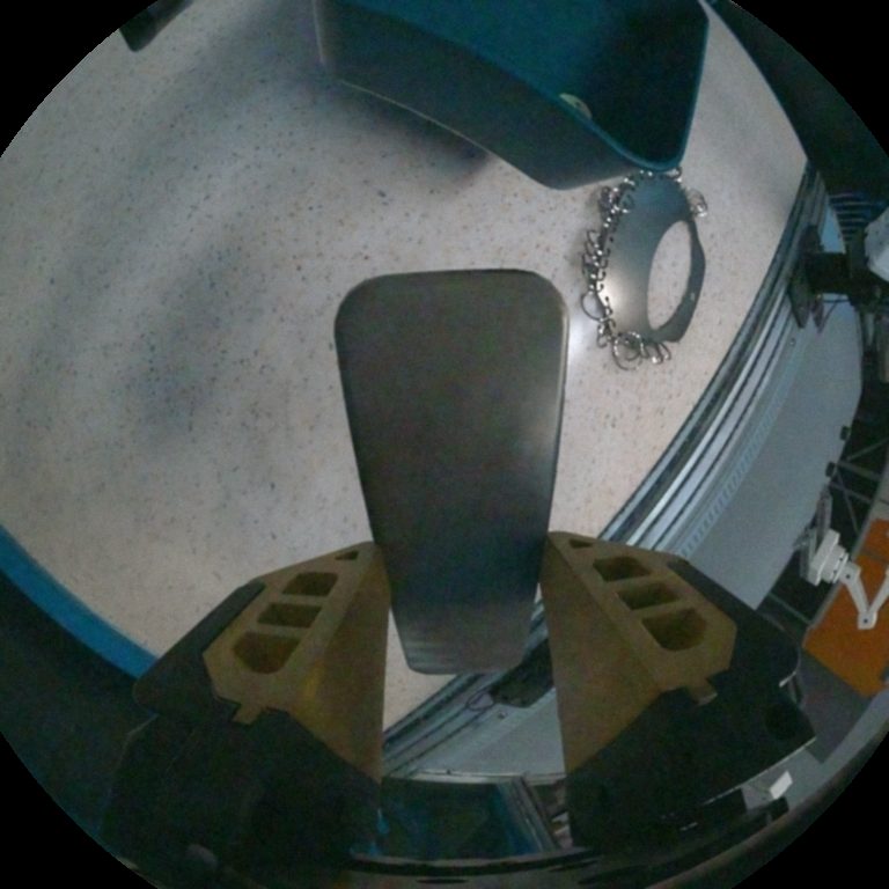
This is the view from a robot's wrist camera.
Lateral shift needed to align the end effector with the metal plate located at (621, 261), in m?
Right: 0.124 metres.
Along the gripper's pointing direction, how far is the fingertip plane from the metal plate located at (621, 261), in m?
0.181 metres.
